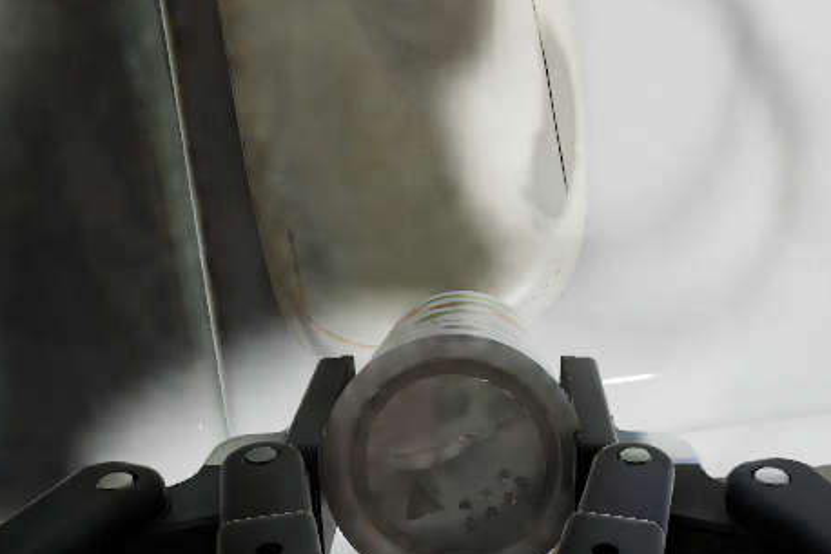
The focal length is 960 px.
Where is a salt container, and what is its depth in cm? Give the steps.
Location: (423, 471)
Endpoints: (330, 512), (562, 390)
Apparent span = √((562 − 330)² + (512 − 390)²) = 262 px
Real span ≈ 4.2 cm
Distance from the camera = focal length × real span / apparent span = 960 × 4.2 / 262 = 15.4 cm
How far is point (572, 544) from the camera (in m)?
0.111
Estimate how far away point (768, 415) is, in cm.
38.4
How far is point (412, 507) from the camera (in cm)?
15.5
